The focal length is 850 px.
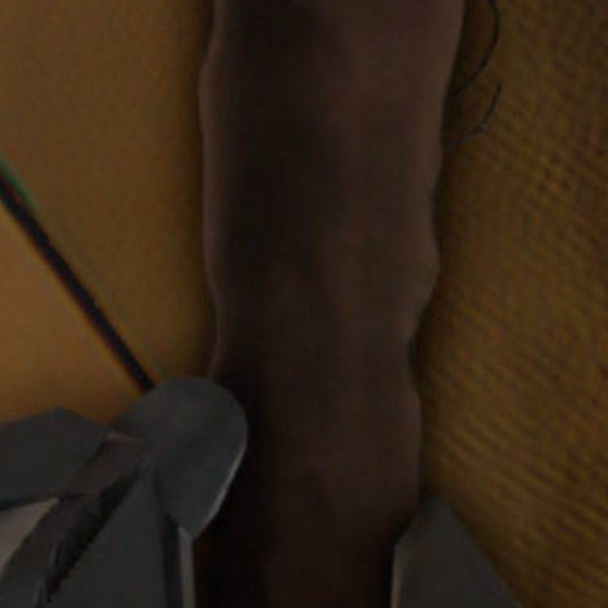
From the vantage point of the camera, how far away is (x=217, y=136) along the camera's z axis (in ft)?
0.28

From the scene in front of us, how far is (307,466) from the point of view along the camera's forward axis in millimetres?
93

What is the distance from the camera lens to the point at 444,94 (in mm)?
87

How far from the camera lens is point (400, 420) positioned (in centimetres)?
9.2

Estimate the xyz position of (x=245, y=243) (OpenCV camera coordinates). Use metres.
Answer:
(-0.006, -0.006, 0.088)

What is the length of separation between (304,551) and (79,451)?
1.49 inches

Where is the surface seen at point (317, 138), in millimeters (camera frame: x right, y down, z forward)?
(1, -17, 85)

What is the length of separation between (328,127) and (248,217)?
0.01m

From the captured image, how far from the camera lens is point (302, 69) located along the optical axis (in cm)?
8.4

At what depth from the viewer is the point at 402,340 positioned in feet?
0.30

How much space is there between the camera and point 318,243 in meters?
0.09

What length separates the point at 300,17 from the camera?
0.08 metres

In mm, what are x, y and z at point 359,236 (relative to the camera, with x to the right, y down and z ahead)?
(6, -7, 88)

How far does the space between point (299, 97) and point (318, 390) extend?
31 mm

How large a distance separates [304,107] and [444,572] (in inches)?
1.90

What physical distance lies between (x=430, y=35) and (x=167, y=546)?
0.06m

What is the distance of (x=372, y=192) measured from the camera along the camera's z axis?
0.285 feet
